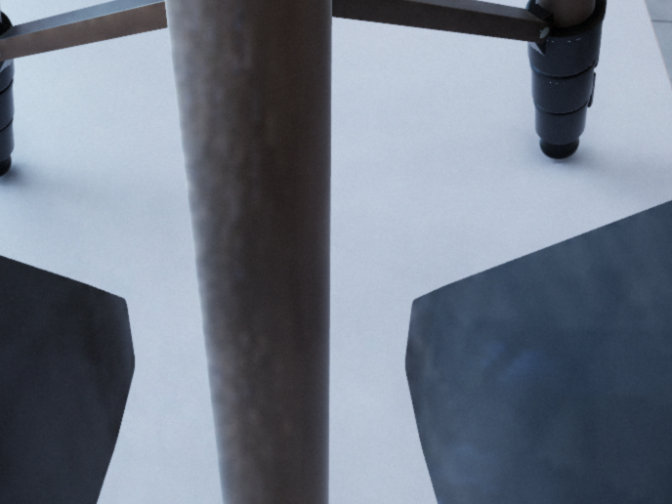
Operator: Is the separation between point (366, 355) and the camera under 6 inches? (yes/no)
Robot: no
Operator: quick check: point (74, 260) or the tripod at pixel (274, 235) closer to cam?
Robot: the tripod at pixel (274, 235)
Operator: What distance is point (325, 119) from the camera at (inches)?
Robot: about 3.4 inches
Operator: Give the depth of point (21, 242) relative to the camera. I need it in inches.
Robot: about 11.2 inches
